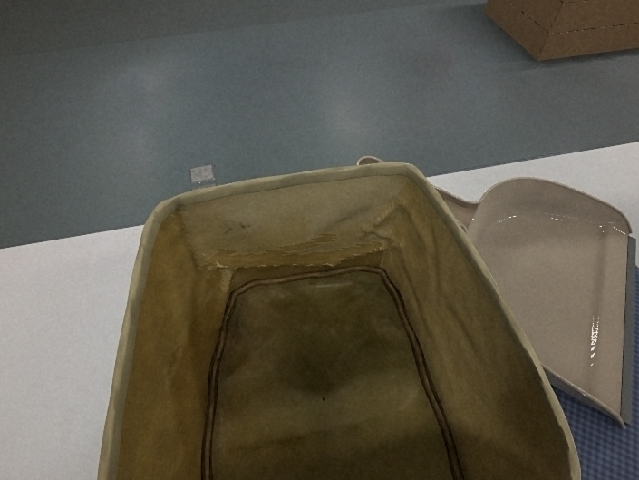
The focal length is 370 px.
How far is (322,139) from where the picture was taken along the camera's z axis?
5.871ft

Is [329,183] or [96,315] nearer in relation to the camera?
[329,183]

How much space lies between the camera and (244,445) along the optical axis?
302mm

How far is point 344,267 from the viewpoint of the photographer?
403 mm

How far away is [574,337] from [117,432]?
0.388m

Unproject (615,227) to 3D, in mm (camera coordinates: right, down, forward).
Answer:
(342, -15, 430)

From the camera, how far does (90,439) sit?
35.2 cm

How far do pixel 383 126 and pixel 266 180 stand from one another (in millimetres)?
1671

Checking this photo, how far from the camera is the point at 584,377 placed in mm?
332

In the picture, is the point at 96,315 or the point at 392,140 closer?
the point at 96,315

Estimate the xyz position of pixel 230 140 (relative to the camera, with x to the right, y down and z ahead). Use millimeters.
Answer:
(-437, -491, 1805)

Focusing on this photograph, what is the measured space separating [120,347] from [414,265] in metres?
0.244

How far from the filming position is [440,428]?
306mm

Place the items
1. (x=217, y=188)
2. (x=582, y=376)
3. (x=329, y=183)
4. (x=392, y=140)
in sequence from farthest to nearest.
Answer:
(x=392, y=140) > (x=582, y=376) > (x=329, y=183) > (x=217, y=188)

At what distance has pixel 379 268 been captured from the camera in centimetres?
40.1

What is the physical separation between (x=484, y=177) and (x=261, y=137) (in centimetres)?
142.0

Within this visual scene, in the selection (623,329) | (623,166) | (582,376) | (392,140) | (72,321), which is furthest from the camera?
(392,140)

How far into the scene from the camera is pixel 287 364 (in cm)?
33.9

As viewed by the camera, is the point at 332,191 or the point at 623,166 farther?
the point at 623,166

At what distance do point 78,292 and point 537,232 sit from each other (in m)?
0.564

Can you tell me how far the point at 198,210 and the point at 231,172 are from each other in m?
1.419

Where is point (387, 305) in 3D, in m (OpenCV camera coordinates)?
(0.070, 0.067, 0.378)

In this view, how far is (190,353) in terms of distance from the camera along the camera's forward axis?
0.994 feet
